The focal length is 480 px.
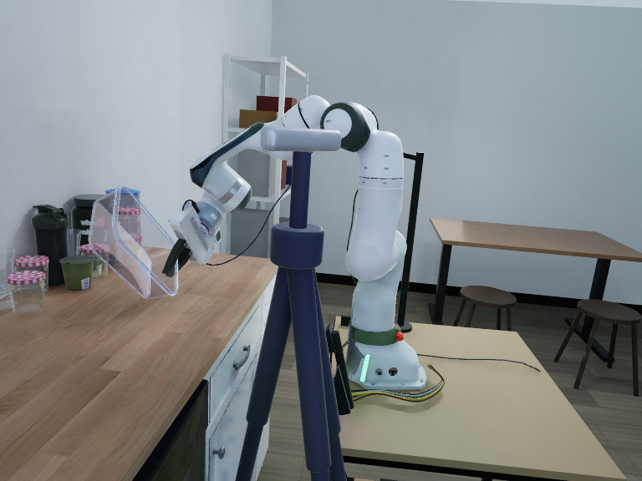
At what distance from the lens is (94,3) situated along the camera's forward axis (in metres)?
1.581

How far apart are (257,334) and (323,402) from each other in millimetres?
963

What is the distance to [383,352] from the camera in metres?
1.218

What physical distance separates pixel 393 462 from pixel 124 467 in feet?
1.755

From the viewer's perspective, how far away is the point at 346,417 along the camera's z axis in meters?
1.089

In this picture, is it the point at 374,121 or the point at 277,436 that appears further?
the point at 277,436

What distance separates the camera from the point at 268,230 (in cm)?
311.3

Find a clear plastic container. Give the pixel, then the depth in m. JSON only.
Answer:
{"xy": [132, 259], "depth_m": 1.055}

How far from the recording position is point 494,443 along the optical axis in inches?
40.25

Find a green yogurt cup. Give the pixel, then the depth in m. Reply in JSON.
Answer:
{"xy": [84, 271], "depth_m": 1.364}

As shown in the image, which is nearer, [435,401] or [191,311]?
[435,401]

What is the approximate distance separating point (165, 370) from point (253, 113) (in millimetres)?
2228

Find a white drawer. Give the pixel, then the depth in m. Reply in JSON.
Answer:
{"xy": [232, 368], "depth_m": 1.308}

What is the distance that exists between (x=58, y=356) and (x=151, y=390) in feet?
0.831

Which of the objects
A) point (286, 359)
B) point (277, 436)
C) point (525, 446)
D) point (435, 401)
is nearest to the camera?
point (525, 446)

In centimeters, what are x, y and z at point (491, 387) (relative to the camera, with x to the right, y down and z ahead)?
(45.0, 38.7, 125.8)

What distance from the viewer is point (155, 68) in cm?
203.3

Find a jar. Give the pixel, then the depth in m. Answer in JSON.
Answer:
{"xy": [22, 296], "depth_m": 1.172}

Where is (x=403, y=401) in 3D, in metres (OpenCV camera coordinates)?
(0.201, 0.393, 1.167)

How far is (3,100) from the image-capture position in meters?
1.240

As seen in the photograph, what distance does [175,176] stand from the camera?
233.8 cm
